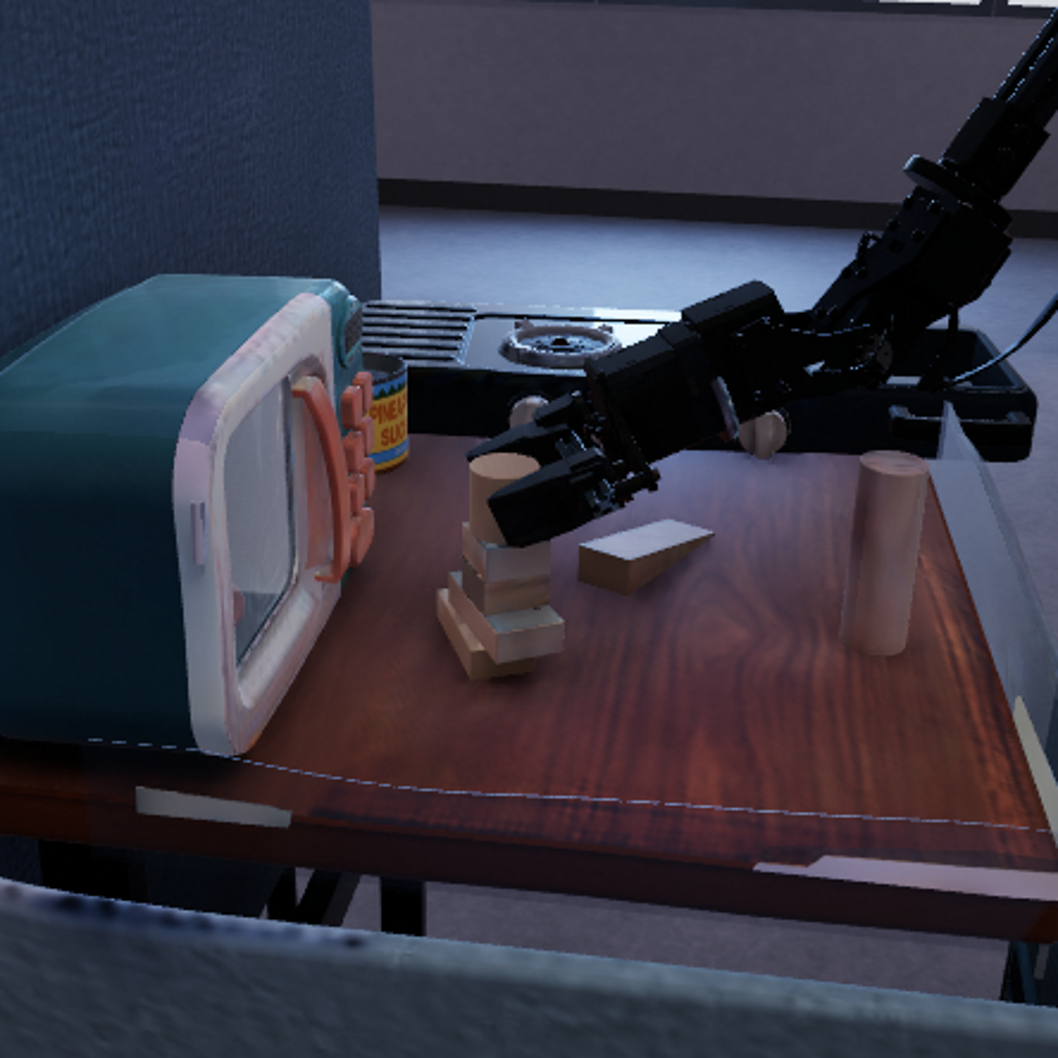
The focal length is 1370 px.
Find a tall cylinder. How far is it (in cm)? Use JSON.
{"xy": [901, 506], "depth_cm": 59.0}
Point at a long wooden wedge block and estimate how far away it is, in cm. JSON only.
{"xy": [623, 575], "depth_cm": 66.4}
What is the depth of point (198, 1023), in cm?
29.1
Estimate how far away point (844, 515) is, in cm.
76.7
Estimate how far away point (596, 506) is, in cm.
54.1
